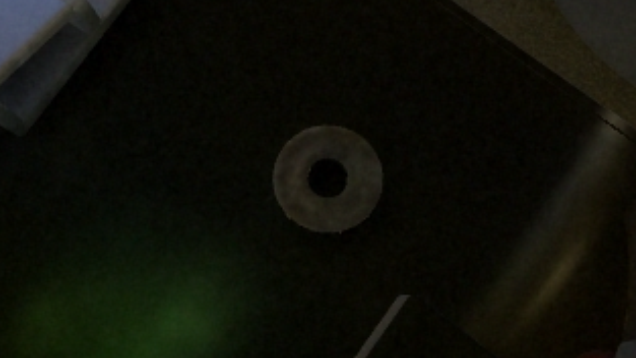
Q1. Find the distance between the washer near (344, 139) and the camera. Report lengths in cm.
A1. roughly 10.7 centimetres

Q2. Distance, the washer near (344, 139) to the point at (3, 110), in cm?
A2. roughly 5.8 centimetres

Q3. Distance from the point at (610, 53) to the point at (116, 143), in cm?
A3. roughly 93.0 centimetres

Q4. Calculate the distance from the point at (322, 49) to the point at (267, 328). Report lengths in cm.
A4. roughly 5.1 centimetres

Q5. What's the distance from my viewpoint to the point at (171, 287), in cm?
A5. roughly 10.4 centimetres

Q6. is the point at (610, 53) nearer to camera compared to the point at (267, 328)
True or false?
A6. false

